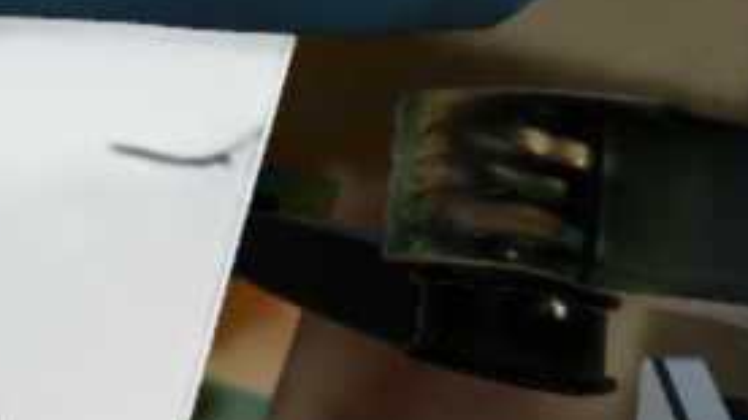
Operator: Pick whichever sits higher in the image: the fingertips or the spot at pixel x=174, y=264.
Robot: the spot at pixel x=174, y=264
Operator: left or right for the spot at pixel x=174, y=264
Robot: left
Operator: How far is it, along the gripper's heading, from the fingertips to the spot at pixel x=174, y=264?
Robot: about 131 mm
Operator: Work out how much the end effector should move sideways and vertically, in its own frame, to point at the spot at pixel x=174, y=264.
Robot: left: 38 mm; down: 53 mm
